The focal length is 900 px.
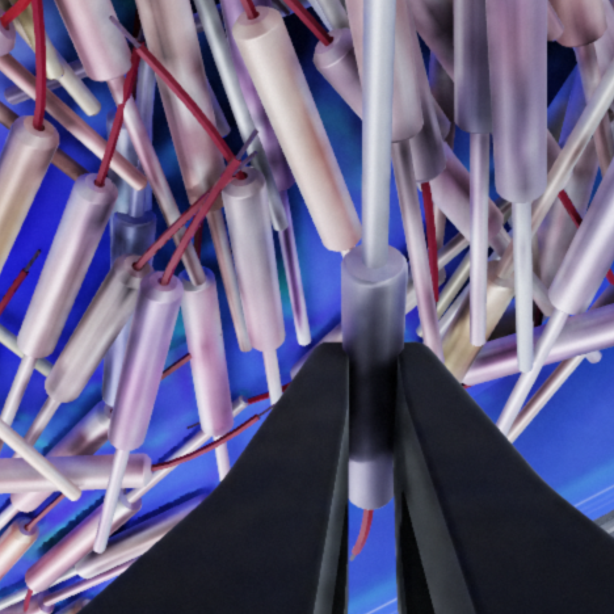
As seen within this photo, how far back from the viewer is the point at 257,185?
0.380 ft

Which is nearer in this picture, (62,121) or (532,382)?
(62,121)

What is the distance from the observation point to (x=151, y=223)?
0.417 feet

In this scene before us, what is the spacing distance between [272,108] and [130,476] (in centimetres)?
8.0

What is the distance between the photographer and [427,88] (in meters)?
0.10

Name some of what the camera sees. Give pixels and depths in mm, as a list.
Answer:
- cylindrical component [381,293]: 78 mm
- slim cylinder [525,108]: 93 mm

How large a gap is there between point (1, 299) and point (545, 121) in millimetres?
90

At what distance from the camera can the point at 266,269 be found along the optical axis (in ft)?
0.42

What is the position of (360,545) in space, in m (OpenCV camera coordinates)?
(0.007, 0.031, 0.119)

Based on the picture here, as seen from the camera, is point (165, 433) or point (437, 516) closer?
point (437, 516)

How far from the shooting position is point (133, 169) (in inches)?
4.75

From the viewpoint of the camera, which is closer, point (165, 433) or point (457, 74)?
point (457, 74)

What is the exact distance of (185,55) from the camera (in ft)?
0.34

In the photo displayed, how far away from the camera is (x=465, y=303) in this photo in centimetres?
12.7

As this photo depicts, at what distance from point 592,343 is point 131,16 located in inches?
3.06

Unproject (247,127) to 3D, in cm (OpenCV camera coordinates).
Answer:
(-0.8, -2.3, 11.4)

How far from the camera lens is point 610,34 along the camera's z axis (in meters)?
0.10
